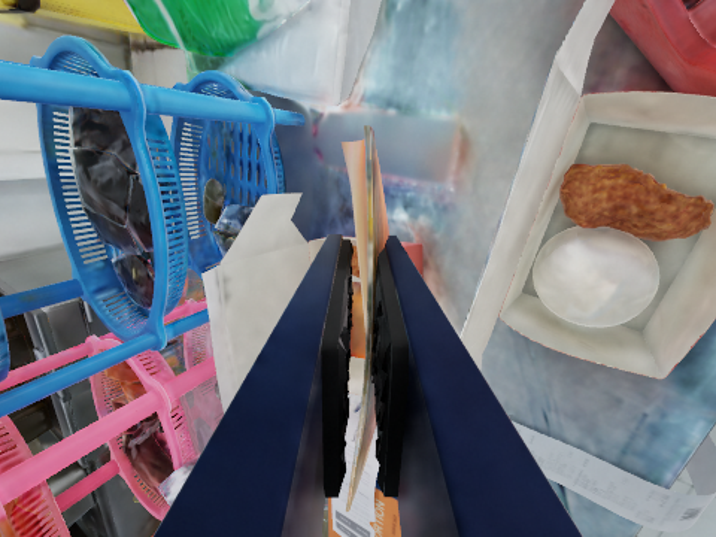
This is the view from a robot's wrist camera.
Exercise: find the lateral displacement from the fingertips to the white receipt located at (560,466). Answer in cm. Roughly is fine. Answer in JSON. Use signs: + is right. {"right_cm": 22}
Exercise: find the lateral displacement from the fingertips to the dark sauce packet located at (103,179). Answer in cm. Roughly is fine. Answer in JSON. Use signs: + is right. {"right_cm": -24}
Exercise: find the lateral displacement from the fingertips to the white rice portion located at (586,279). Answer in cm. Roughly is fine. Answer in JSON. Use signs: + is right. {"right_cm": 17}
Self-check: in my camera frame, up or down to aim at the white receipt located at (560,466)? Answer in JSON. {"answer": "down"}
